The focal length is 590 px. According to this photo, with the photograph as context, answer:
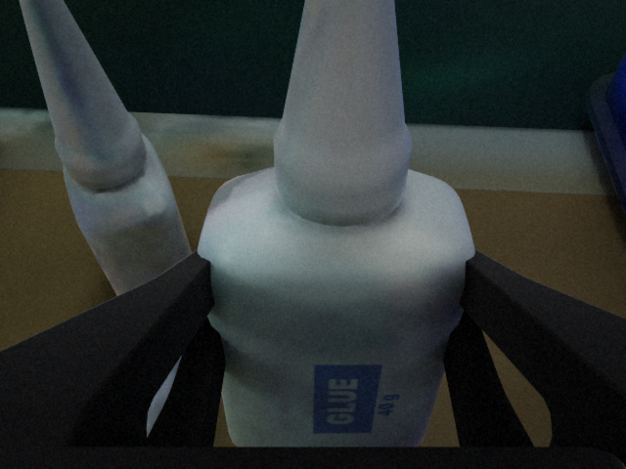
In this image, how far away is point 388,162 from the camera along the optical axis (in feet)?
0.315

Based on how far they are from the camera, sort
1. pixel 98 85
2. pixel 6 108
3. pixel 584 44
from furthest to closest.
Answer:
pixel 584 44, pixel 6 108, pixel 98 85

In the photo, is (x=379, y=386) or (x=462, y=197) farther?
(x=462, y=197)

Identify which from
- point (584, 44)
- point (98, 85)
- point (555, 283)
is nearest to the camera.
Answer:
point (98, 85)

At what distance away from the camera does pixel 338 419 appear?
0.452 ft

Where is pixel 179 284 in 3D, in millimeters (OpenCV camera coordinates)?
(-21, 8, 94)

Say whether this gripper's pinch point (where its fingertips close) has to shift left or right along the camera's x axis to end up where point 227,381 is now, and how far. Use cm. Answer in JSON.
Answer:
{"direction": "left", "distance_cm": 2.4}

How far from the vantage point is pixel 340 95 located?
0.088m

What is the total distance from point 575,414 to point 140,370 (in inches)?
2.05

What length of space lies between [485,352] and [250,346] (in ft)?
0.154

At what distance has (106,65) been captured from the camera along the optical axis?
33.7cm

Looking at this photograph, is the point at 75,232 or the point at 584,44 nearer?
the point at 75,232

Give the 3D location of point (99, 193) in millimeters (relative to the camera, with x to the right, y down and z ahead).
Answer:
(-66, -13, 180)

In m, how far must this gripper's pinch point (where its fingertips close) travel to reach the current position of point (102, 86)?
0.081

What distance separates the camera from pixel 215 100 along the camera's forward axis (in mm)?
321

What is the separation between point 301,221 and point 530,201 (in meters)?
0.200

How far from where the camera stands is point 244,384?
0.423 feet

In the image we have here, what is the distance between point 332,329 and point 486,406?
0.032 metres

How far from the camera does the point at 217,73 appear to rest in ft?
1.094

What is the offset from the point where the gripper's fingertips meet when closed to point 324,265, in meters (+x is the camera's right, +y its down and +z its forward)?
(-0.003, 0.000, -0.030)

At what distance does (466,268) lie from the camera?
108mm

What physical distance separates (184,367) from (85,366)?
0.170 feet

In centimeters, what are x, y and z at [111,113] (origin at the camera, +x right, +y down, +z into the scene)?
(-5.7, -3.4, 16.4)

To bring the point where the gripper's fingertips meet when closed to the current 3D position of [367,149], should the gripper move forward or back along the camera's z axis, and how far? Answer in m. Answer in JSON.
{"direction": "back", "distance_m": 0.040}

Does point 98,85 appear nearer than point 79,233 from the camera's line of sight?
Yes

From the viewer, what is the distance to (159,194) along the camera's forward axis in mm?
186

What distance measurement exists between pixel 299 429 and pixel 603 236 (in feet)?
0.612
